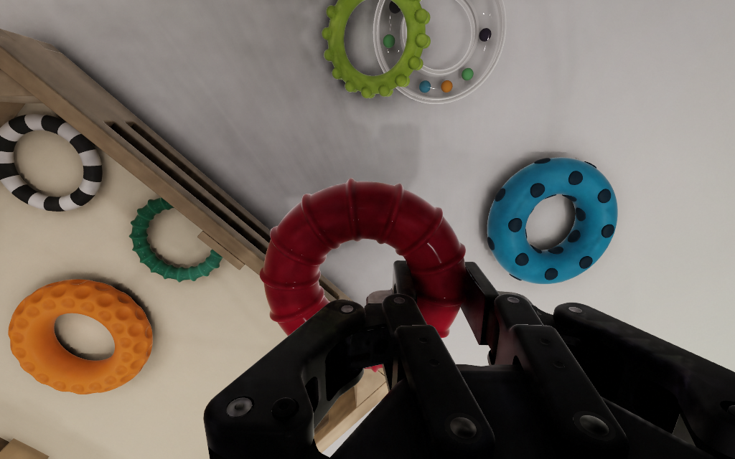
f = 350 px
The approach-axis offset between the TCP and the green ring near (401, 72) is 6.9 cm.
The approach-axis offset between the TCP and the clear ring near (431, 86) is 8.1 cm.
The approach-axis offset between the TCP and the orange ring near (134, 348) is 5.0 cm.
The approach-axis offset between the TCP and the dark green ring near (143, 248) is 6.5 cm.
The approach-axis offset between the TCP and the blue ring near (604, 207) is 8.8 cm.
To center on the green ring near (401, 72), the arm must translate left.
In image space, the end effector points at the orange ring near (134, 348) after moving down.
